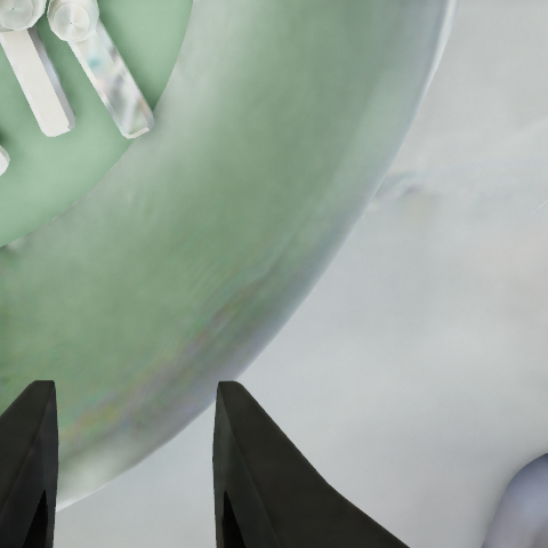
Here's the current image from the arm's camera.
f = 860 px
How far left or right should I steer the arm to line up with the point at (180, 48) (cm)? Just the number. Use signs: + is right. +1.2
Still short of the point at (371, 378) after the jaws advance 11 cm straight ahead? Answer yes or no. Yes.
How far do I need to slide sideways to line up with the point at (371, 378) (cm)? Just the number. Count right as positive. +8.4
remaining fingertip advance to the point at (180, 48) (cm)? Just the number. 16.5
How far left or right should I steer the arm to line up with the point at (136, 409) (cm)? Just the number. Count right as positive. -0.3
